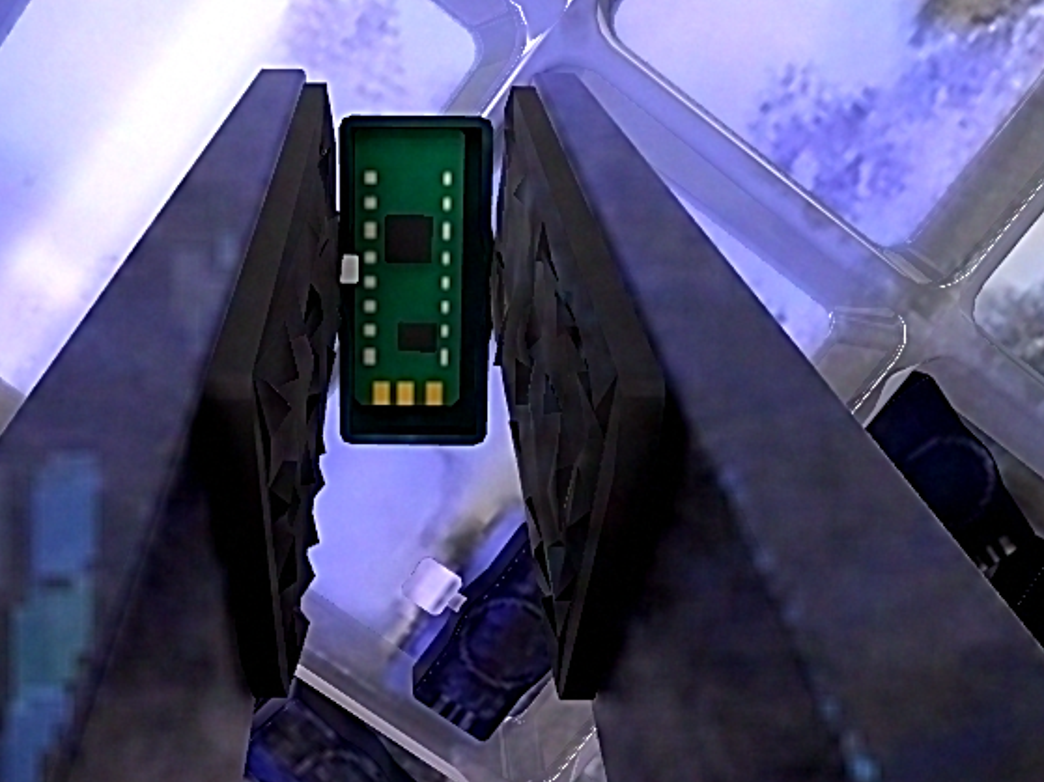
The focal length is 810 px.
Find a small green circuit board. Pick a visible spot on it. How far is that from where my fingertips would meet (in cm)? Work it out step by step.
Where the fingertips would meet: pixel (416, 204), depth ≈ 7.8 cm
Small green circuit board: pixel (411, 346), depth ≈ 8.3 cm
Forward = object depth − fingertip depth = 8.3 − 7.8 = 0.5 cm
Right of the fingertips ≈ 0.0 cm
Down from the fingertips ≈ 1.4 cm
Straight-line distance = √(forward² + right² + down²) = √(0.5² + 0.0² + 1.4²) = 1.5 cm
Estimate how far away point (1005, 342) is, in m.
0.13
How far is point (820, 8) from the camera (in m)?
0.12
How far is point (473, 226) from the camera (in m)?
0.08
